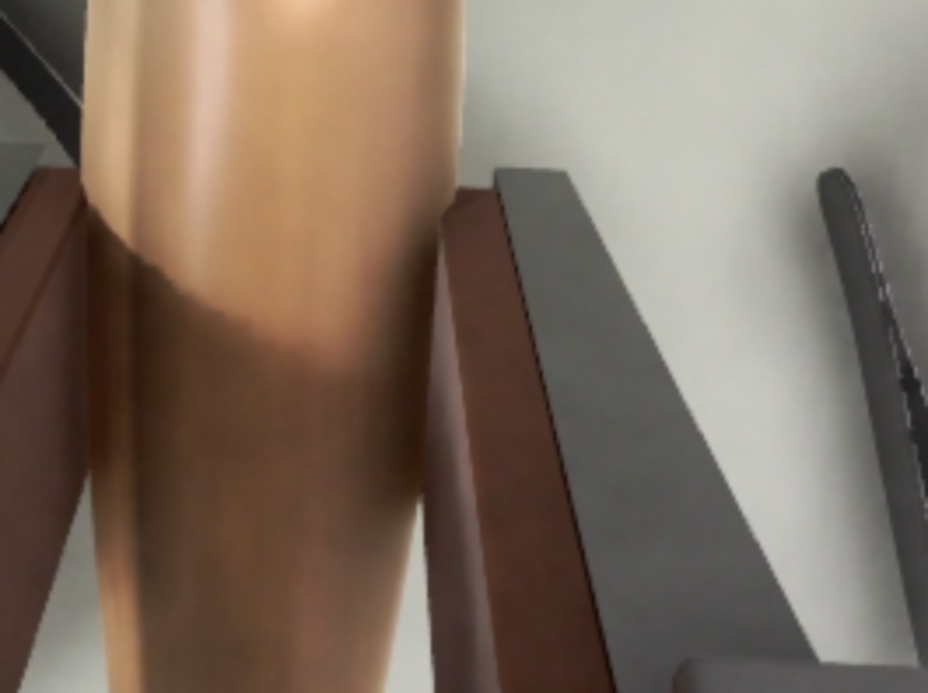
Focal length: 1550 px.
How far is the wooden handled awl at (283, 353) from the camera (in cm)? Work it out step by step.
Actual span ≈ 1.7 cm
Edge pixels: (88, 353), (430, 353)
Span in the image = 430 - 88 = 342 px
Distance from the camera = focal length · actual span / span in the image = 1550 · 1.7 / 342 = 7.7 cm
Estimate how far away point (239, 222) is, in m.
0.070
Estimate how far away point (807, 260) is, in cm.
18.3
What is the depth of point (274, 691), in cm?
7.5
